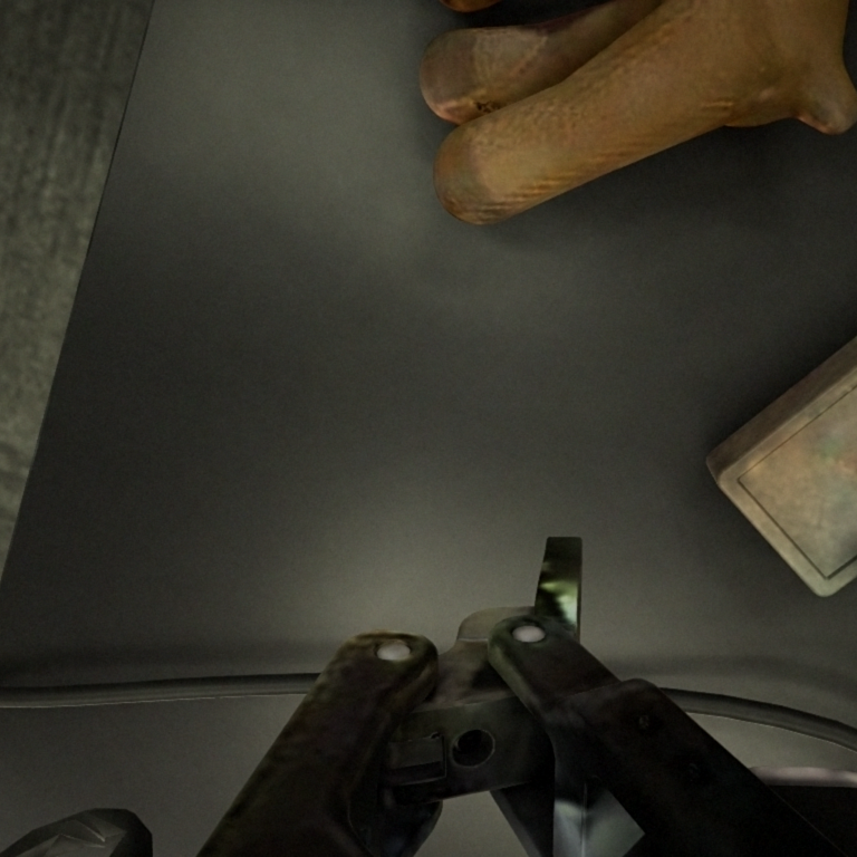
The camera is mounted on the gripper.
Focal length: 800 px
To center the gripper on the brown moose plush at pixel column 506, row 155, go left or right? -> left
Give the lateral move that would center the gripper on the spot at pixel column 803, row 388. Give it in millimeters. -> right: 32 mm
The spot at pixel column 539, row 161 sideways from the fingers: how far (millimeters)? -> left: 46 mm
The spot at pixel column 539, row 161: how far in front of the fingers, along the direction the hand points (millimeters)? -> approx. 65 mm
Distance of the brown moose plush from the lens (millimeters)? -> approx. 209 mm
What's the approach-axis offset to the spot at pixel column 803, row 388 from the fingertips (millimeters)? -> approx. 85 mm
